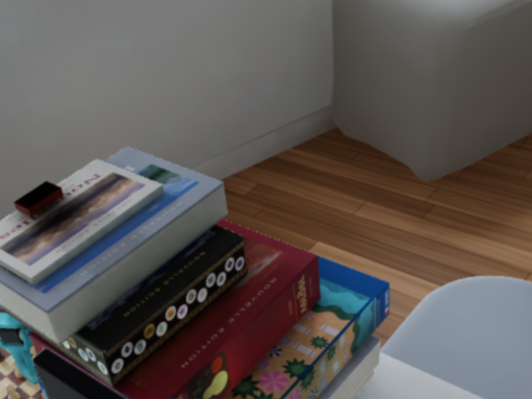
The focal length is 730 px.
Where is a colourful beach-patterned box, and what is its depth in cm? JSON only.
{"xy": [337, 341], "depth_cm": 78.5}
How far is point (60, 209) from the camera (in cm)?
75.9
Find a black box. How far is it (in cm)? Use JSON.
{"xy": [213, 267], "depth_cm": 74.1}
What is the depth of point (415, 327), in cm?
140.4
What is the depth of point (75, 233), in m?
0.720
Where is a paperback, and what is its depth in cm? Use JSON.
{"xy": [48, 238], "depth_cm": 72.2}
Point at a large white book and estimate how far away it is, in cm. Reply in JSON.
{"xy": [363, 364], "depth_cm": 83.2}
